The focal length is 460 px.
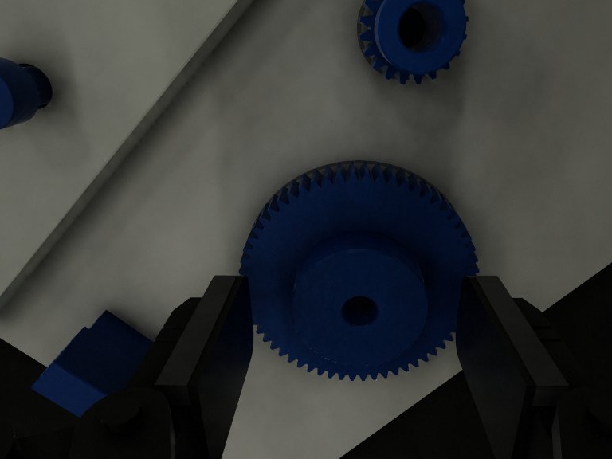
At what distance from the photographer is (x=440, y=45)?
82 mm

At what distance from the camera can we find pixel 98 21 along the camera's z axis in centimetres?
9.3

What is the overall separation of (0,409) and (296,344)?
11.4 cm

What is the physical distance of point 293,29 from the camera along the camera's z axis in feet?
0.338

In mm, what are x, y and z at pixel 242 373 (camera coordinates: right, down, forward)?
(-14, 31, 101)

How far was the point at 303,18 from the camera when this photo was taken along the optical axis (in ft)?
0.334

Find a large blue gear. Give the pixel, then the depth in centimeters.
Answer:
(381, 280), 10.3 centimeters

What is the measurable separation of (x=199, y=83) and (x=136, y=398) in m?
0.072

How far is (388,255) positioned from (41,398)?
0.441ft

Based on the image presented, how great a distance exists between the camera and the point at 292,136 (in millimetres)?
113

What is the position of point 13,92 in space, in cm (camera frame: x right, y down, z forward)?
(-5.2, -2.5, 8.6)

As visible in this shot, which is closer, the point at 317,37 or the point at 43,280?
the point at 317,37

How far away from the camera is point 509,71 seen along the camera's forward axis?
0.336 ft

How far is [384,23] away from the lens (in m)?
0.081

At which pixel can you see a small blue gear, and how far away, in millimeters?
(449, 17), 79 millimeters

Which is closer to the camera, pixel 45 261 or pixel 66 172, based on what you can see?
pixel 66 172

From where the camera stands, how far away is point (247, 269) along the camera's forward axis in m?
0.118

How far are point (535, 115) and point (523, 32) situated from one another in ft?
0.064

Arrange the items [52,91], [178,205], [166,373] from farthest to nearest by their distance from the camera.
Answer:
[178,205], [52,91], [166,373]
